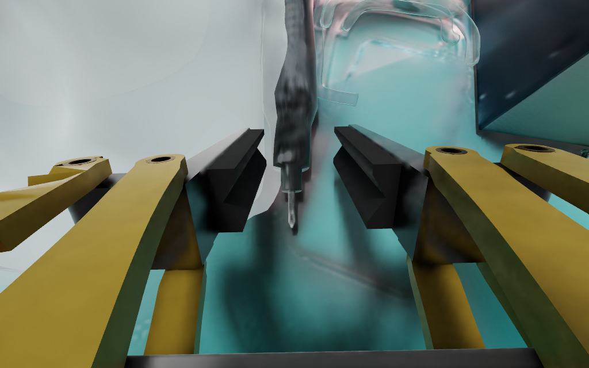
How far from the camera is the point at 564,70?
0.107 m

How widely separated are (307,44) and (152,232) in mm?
152

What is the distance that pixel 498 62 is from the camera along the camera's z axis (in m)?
0.149

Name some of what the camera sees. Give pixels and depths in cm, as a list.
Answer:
- clear bent strip (349,100): 14.5 cm

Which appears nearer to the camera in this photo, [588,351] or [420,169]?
[588,351]

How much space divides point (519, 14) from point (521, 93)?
53mm

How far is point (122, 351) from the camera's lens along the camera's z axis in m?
0.017

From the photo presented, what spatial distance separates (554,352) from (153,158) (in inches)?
2.53

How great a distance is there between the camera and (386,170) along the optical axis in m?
0.064

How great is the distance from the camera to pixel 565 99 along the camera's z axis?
0.122 m

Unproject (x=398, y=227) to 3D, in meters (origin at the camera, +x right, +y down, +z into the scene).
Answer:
(0.029, 0.012, 0.067)

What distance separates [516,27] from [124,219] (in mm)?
210

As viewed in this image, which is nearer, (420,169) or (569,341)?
(569,341)

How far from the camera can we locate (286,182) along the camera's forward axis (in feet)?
0.432

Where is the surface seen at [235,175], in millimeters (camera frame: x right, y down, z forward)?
(-16, -2, 65)

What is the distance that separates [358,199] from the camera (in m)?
0.082

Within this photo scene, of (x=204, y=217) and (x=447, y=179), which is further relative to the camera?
(x=204, y=217)

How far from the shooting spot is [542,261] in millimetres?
20
